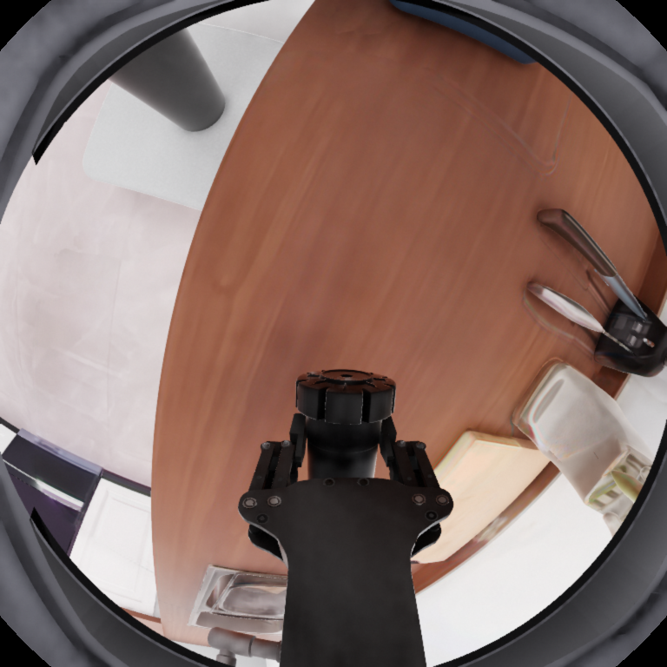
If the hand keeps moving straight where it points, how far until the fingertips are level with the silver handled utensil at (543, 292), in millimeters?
94 mm ahead.
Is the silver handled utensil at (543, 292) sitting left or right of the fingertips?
The silver handled utensil at (543, 292)? right.
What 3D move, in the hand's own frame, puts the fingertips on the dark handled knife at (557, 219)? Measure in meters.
It's 0.199 m to the right, 0.139 m up and 0.087 m forward in the gripper's frame.
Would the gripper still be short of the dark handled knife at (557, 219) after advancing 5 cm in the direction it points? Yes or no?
yes
